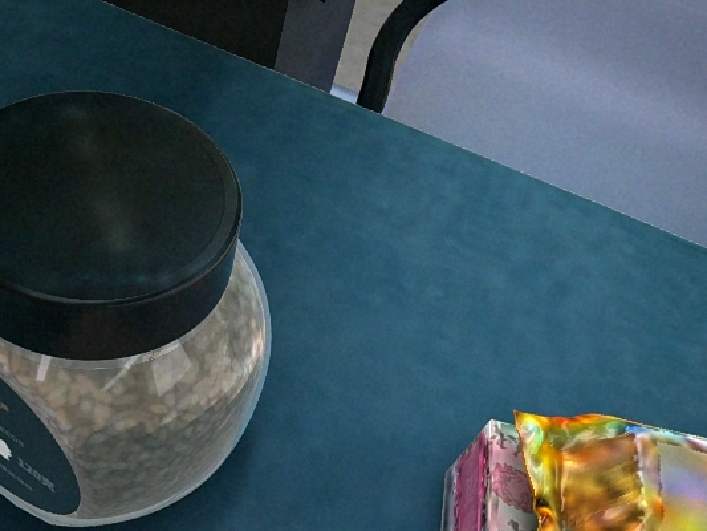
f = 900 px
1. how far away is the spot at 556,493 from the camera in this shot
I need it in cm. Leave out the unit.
23.1
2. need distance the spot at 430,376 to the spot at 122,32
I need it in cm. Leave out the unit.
20.5
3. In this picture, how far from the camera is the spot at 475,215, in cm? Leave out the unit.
36.8
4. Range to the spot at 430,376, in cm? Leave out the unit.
31.2
